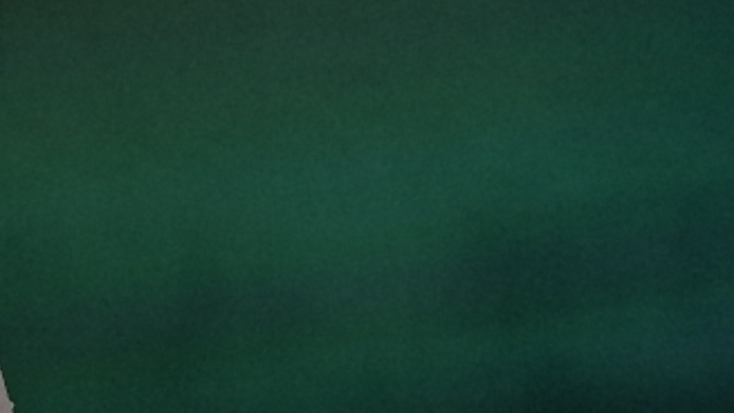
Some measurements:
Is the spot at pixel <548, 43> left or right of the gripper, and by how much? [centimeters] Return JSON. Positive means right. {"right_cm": 2.7}
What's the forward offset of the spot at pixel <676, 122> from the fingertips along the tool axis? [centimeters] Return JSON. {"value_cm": 13.2}
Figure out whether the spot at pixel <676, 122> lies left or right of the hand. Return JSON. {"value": "right"}
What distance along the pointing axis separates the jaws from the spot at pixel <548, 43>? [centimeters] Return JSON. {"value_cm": 13.9}
